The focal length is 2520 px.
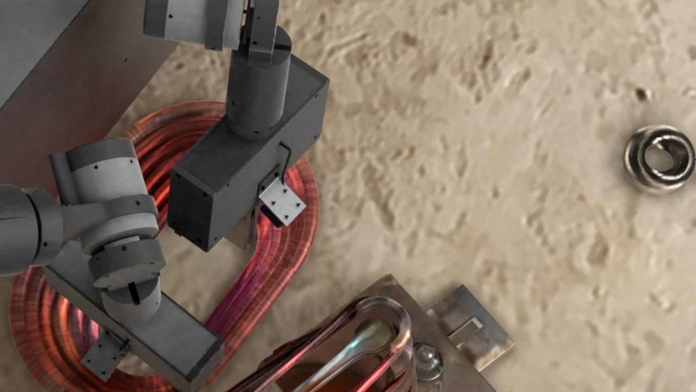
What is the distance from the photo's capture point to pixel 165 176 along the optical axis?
2.247 metres

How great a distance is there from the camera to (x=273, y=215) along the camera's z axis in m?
2.105

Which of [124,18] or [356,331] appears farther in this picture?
[124,18]

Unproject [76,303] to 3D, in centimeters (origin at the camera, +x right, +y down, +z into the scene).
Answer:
(-22.5, 8.9, 209.1)

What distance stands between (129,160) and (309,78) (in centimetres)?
24.0

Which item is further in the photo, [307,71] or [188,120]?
[188,120]

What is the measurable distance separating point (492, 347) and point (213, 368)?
10.34 inches

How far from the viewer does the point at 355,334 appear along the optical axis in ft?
6.330

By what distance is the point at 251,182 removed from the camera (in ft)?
6.767

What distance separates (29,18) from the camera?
196.3cm

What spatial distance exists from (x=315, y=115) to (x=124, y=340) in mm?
246

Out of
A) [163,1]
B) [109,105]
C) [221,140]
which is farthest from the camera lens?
[109,105]

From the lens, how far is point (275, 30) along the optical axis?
1.911 m

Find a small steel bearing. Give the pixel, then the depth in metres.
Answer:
(651,182), 2.255 metres

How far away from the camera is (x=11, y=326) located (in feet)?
7.201

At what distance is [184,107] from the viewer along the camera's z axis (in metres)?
2.270

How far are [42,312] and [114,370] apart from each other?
83 millimetres

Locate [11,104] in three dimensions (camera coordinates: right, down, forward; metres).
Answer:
(-0.260, -0.071, 1.947)
